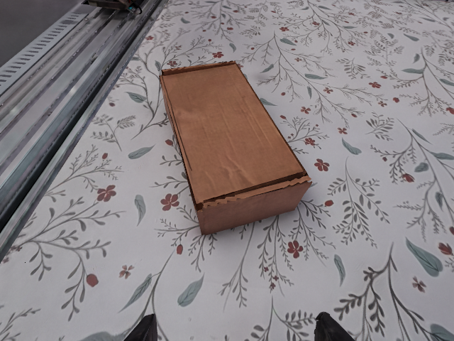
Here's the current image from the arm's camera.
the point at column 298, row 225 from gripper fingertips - 15.1 centimeters
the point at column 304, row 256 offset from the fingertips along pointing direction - 10.7 centimeters
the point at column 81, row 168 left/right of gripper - left
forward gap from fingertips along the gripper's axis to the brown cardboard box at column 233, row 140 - 14.9 centimeters
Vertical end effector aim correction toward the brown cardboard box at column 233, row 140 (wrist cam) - up
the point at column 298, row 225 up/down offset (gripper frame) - 4.2 centimeters down
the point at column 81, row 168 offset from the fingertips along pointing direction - 17.4 centimeters
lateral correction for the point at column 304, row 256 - right
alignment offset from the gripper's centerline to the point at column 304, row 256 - 6.3 centimeters right, 5.8 centimeters down
